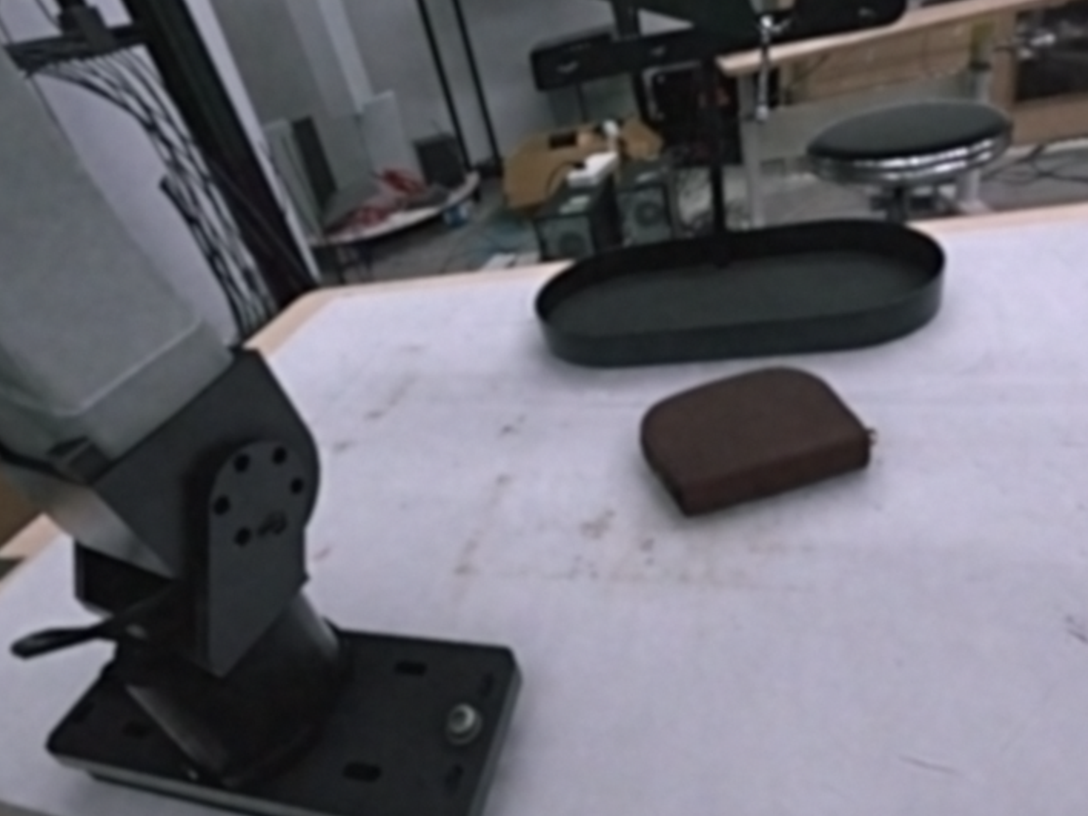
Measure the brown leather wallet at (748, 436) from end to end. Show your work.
True span ≈ 10.9 cm
Edge pixels: (647, 466), (849, 408)
Span in the image = √((849 - 647)² + (466 - 408)²) = 210 px
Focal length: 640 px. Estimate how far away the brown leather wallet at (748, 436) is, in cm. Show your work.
Depth = focal length · true span / span in the image = 640 · 10.9 / 210 = 33.2 cm
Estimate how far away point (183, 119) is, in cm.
130.6
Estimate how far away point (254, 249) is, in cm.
146.4
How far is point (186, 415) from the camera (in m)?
0.191
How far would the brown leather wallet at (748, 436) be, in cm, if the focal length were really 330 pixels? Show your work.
Depth = focal length · true span / span in the image = 330 · 10.9 / 210 = 17.1 cm
